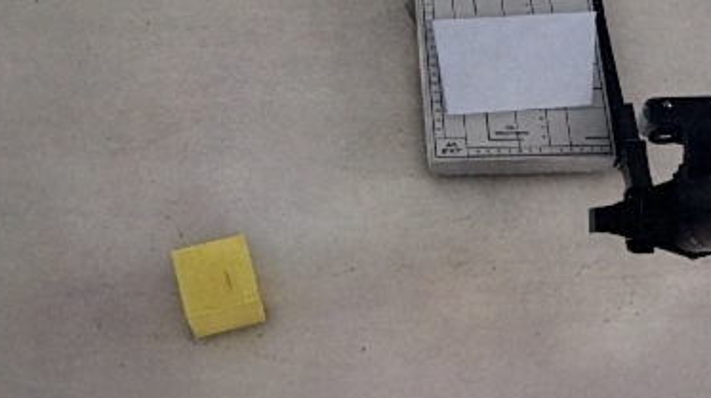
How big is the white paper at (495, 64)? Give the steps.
True size: about 15.4 cm
Edges: (440, 67), (594, 59)
Size in pixels = sqrt((594 - 440)^2 + (67 - 59)^2) = 154 px
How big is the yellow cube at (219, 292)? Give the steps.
True size: about 7.8 cm
Edges: (207, 244), (228, 329)
Size in pixels = sqrt((228 - 207)^2 + (329 - 244)^2) = 88 px
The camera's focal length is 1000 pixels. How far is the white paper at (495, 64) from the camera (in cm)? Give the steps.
Distance from the camera = focal length * true size / size in pixels = 1000 * 15.4 / 154 = 100.0 cm
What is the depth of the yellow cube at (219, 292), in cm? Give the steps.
Distance from the camera = focal length * true size / size in pixels = 1000 * 7.8 / 88 = 88.6 cm
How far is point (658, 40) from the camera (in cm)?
105.4
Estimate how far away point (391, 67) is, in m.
1.00
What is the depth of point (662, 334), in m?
0.93
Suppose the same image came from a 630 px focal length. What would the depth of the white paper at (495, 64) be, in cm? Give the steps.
Distance from the camera = focal length * true size / size in pixels = 630 * 15.4 / 154 = 63.0 cm
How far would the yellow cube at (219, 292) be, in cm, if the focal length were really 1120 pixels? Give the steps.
Distance from the camera = focal length * true size / size in pixels = 1120 * 7.8 / 88 = 99.3 cm
